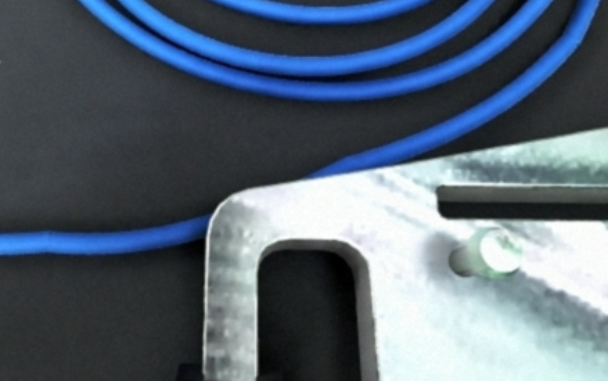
I need the actual distance from point <292, 363> to point <374, 211>, not the on-screen one.
a. 3 cm
b. 1 cm
c. 10 cm
d. 5 cm

d

what depth is point <438, 72> at
a. 19 cm
b. 4 cm
c. 12 cm
d. 7 cm

a

Does point <107, 148> fall at a range of less than 40 cm from the camera?
a. Yes
b. No

a

Please report the distance between the lens and point <533, 103>.
a. 10 cm
b. 20 cm

b

I'm trying to figure out if point <560, 7> or point <292, 363> is closer to the camera. Which?
a. point <560, 7>
b. point <292, 363>

b

